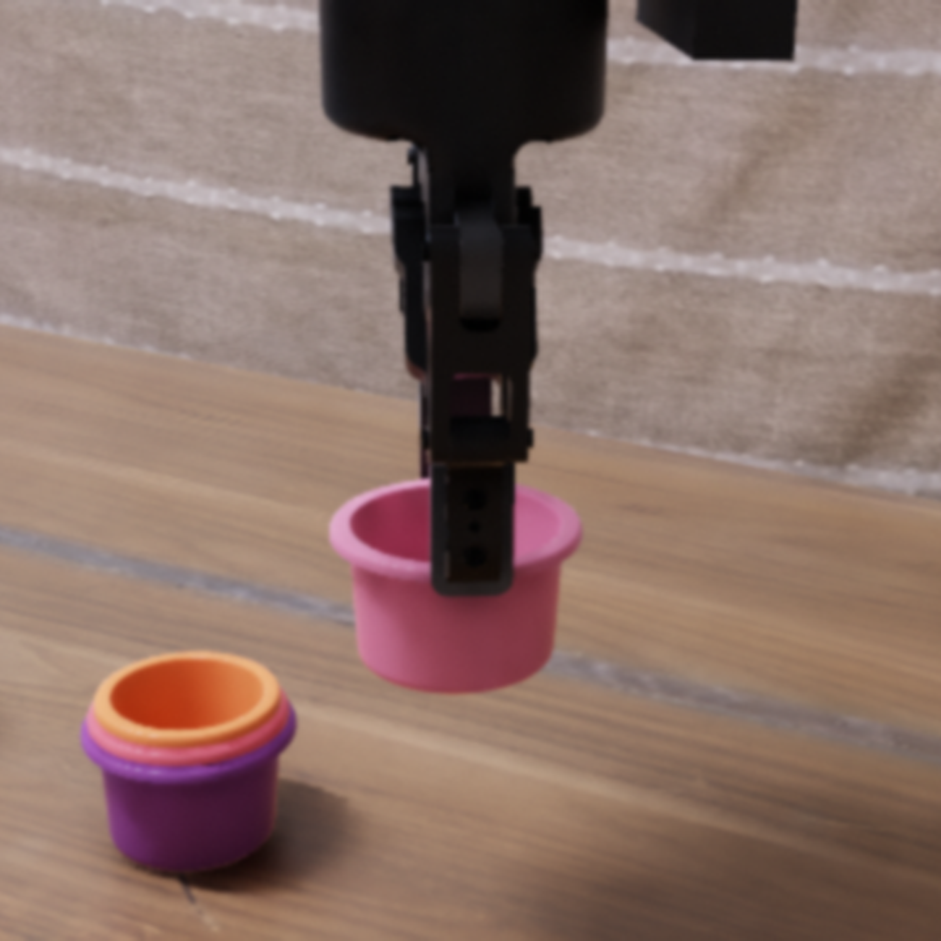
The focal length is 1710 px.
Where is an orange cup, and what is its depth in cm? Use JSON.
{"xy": [181, 693], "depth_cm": 57.9}
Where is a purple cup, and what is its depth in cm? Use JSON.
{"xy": [165, 803], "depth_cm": 53.5}
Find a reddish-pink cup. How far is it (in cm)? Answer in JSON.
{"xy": [160, 756], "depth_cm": 52.6}
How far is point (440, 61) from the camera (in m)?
0.414
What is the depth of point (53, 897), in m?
0.534
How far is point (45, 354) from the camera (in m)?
1.046
